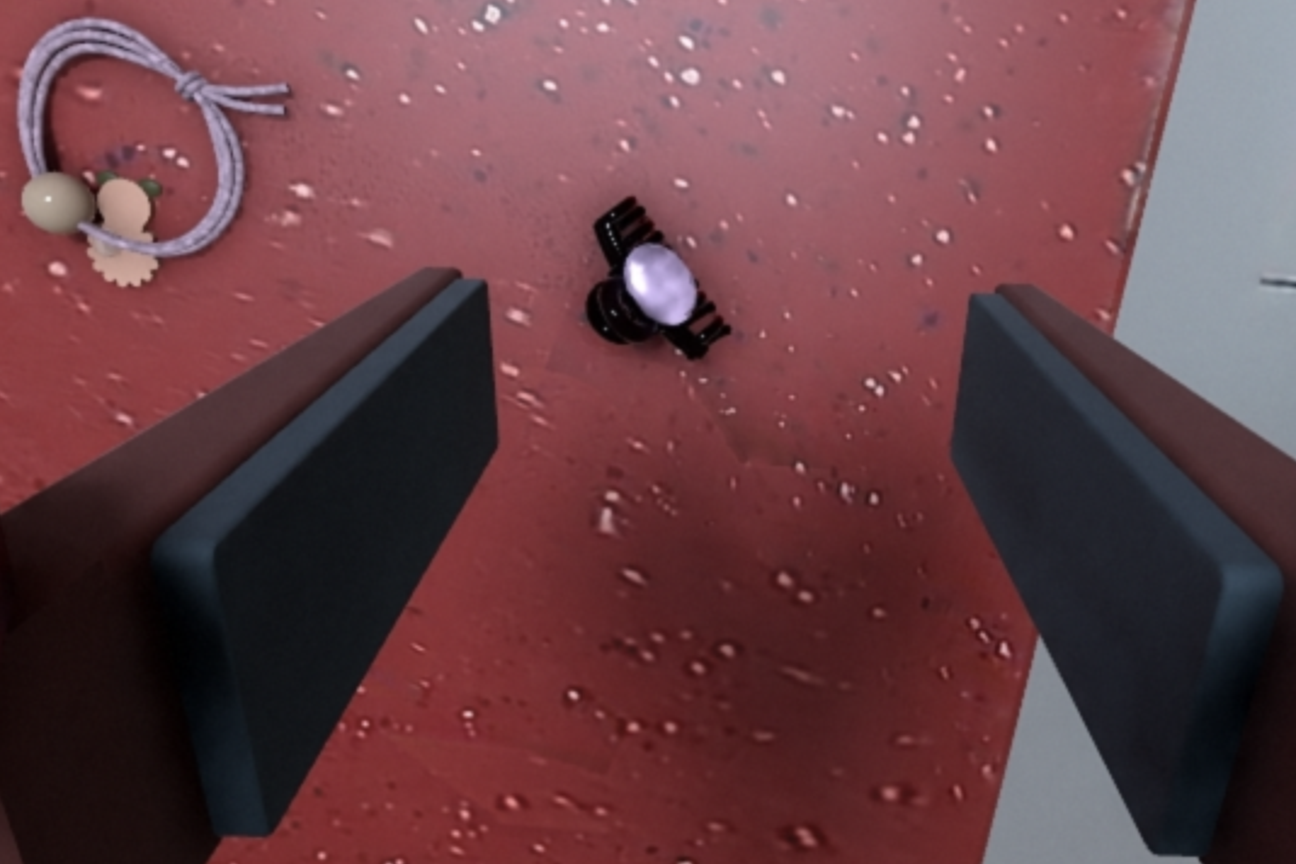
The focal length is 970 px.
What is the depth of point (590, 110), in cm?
23.5
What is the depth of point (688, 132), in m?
0.236
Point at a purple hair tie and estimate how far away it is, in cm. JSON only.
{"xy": [115, 246], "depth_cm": 23.5}
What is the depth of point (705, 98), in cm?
23.4
